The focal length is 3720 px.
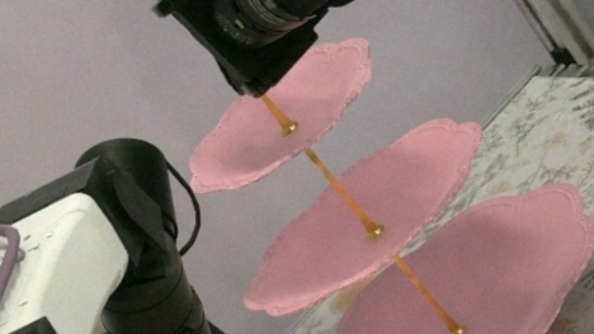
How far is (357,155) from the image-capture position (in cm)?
289.9

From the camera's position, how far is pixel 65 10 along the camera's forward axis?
2751 millimetres

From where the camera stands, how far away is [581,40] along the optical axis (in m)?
2.989

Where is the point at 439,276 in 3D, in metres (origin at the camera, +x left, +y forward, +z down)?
(-0.103, 2.692, 0.079)

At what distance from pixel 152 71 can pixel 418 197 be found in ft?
0.974

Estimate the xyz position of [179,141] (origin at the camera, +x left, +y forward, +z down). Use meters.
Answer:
(0.089, 2.809, -0.019)

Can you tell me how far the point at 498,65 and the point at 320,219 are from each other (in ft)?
1.220

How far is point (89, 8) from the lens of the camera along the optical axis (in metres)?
2.762

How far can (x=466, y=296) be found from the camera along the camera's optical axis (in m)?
2.653

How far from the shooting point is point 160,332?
2.199 m

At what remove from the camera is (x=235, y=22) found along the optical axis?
2.402 m

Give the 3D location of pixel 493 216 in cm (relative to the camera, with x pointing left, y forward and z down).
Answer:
(-14.2, 268.7, 3.6)

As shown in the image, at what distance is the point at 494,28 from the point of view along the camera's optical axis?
296.8cm

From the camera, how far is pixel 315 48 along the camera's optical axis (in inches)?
102.18
